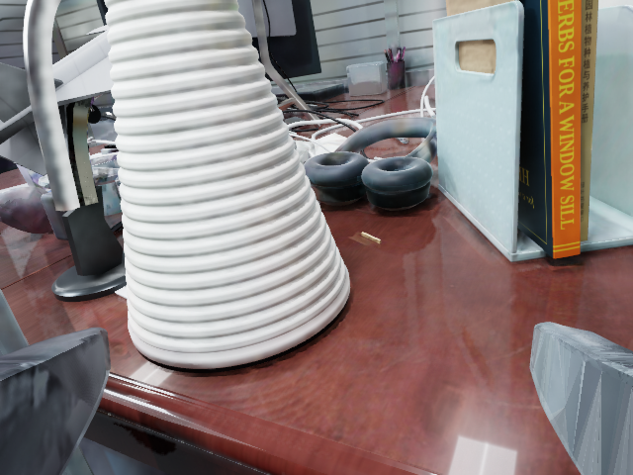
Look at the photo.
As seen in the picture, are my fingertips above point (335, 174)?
no

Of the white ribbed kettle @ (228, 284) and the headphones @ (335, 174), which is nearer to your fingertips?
white ribbed kettle

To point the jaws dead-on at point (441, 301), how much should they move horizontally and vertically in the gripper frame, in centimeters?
right 8.9 / down 6.8

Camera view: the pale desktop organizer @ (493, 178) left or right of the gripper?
right

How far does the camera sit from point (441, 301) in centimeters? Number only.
32.1

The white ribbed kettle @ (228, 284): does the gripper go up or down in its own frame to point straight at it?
down

